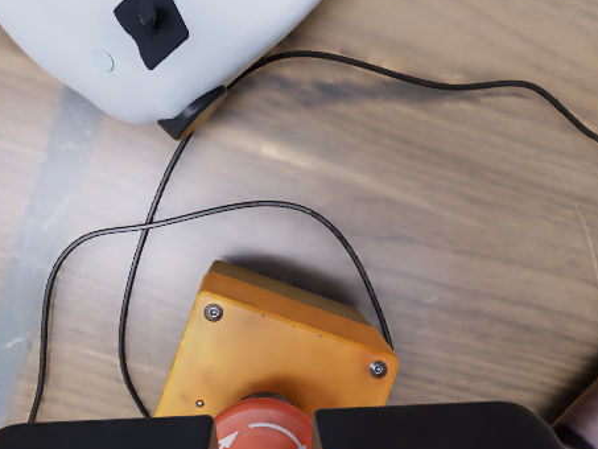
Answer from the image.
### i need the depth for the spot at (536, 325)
25.0 centimetres

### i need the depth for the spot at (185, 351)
17.3 centimetres

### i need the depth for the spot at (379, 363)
17.9 centimetres

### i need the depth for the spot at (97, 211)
23.0 centimetres

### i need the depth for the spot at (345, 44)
23.1 centimetres

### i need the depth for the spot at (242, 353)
17.5 centimetres

